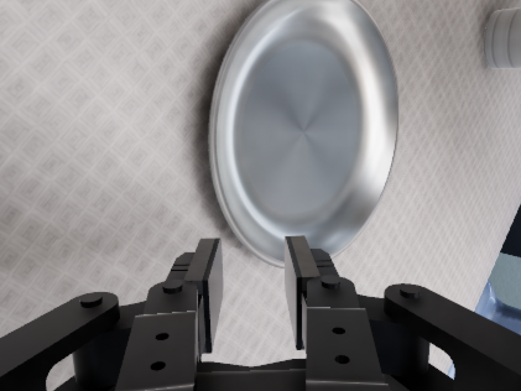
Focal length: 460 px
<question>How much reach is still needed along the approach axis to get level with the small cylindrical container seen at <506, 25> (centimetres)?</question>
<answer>22.7</answer>
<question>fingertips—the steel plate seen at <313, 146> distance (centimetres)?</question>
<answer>11.2</answer>
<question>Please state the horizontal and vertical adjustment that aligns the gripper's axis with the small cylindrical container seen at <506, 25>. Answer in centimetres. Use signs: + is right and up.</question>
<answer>19.7, 10.3</answer>
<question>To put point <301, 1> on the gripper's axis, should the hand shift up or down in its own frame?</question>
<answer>up</answer>
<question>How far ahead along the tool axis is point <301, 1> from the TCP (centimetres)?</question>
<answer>8.4</answer>
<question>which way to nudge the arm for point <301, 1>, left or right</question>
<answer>right</answer>
